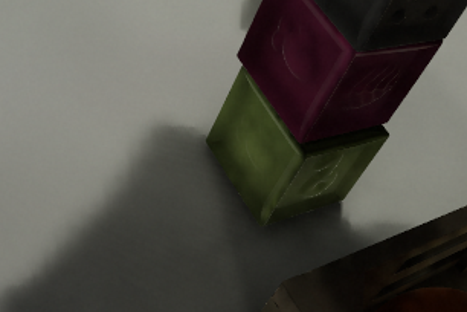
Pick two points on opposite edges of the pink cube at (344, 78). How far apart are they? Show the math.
True span ≈ 7.5 cm
Endpoints: (249, 30), (398, 105)
Span in the image = √((398 − 249)² + (105 − 30)²) = 167 px
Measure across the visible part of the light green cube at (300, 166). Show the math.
True span ≈ 7.4 cm
Endpoints: (210, 128), (351, 188)
Span in the image = √((351 − 210)² + (188 − 128)²) = 153 px
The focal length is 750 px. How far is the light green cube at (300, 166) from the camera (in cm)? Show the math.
Distance = focal length × true span / span in the image = 750 × 7.4 / 153 = 36.3 cm
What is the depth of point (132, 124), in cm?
35.5
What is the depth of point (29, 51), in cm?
36.0
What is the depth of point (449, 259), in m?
0.362
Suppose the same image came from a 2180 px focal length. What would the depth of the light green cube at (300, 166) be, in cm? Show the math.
Distance = focal length × true span / span in the image = 2180 × 7.4 / 153 = 105.4 cm
